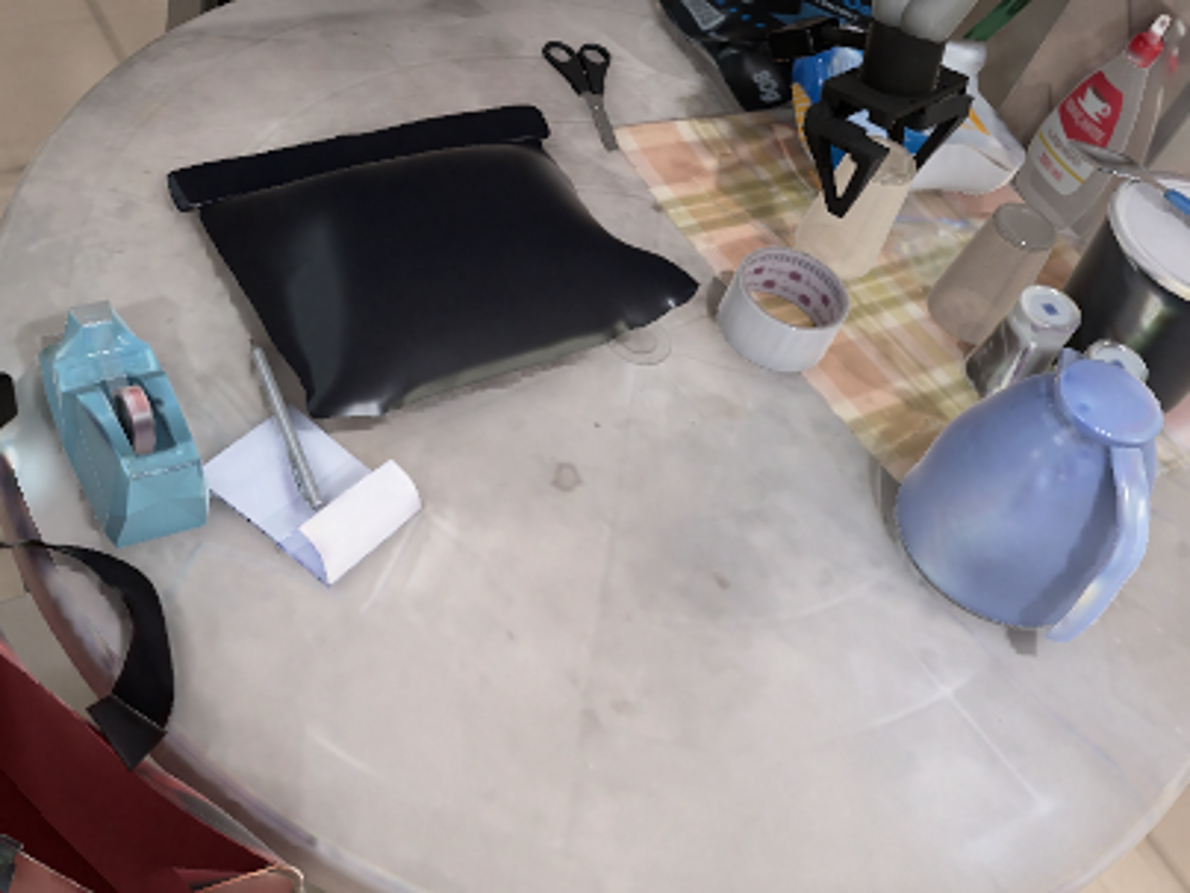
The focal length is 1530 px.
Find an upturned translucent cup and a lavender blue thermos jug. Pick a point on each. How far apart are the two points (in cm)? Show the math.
Upturned translucent cup: at (961, 293), depth ≈ 120.0 cm
Lavender blue thermos jug: at (1000, 523), depth ≈ 98.7 cm
Gap in the image plane ≈ 17.2 cm
Depth gap = 120.0 − 98.7 = 21.3 cm
Distance = √(gap in the image plane² + depth gap²) = √(17.2² + 21.3²) = 27.4 cm
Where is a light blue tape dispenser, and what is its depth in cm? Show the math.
Pixel: (160, 502)
Edges: (72, 306), (166, 536)
Size in pixels = √((166 − 72)² + (536 − 306)²) = 248 px
Actual size ≈ 16.0 cm
Distance = focal length × actual size / size in pixels = 1530 × 16.0 / 248 = 98.7 cm
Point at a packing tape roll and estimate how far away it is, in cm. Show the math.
Pixel: (770, 263)
Edges: (730, 283), (834, 335)
Size in pixels = √((834 − 730)² + (335 − 283)²) = 116 px
Actual size ≈ 8.5 cm
Distance = focal length × actual size / size in pixels = 1530 × 8.5 / 116 = 112.1 cm
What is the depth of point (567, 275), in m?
1.088
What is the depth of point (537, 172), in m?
1.152
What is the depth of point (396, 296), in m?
1.035
